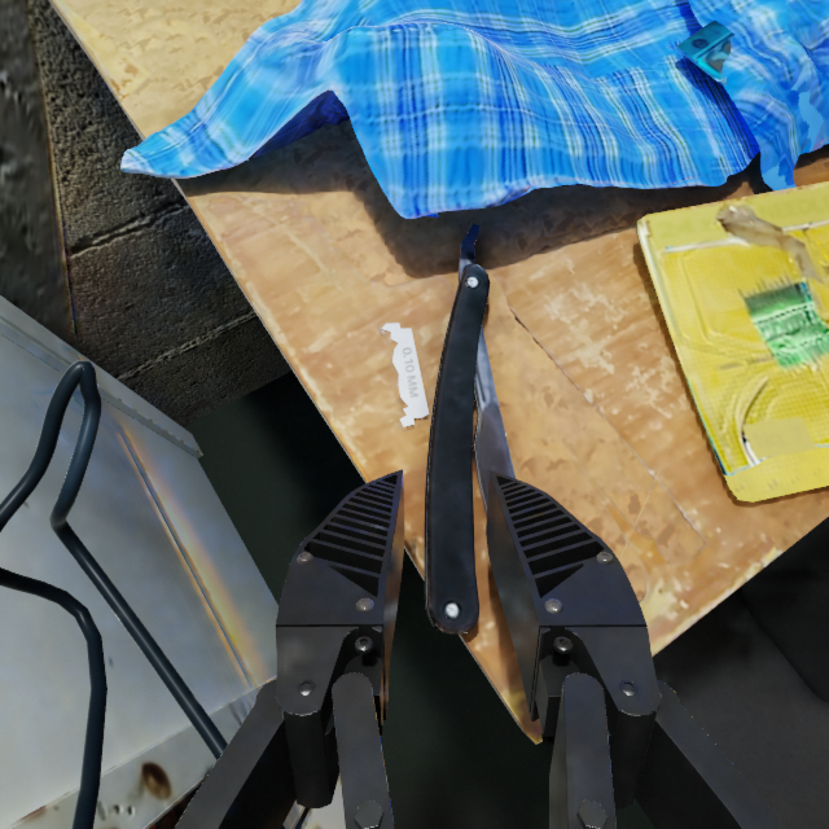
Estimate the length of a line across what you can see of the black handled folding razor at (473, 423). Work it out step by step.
Actual span: about 13.9 cm
Endpoints: (460, 634), (484, 269)
Apparent span = sqrt((484 - 460)^2 + (634 - 269)^2) = 366 px
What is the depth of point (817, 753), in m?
0.51
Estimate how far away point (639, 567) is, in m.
0.21
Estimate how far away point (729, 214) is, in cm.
23.8
